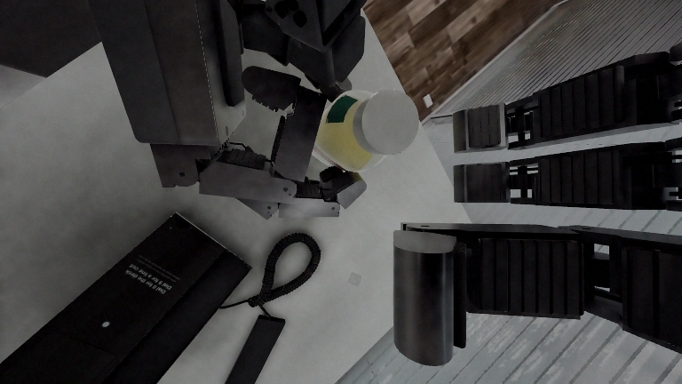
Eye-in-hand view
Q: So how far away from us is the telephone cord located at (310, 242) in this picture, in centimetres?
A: 32.5 cm
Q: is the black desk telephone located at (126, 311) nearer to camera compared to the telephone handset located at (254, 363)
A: yep
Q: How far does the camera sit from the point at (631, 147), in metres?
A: 0.077 m
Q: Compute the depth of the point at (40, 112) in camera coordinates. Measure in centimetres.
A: 21.3 cm
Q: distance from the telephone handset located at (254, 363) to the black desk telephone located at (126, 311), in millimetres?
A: 217 mm
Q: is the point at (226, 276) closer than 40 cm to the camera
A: yep
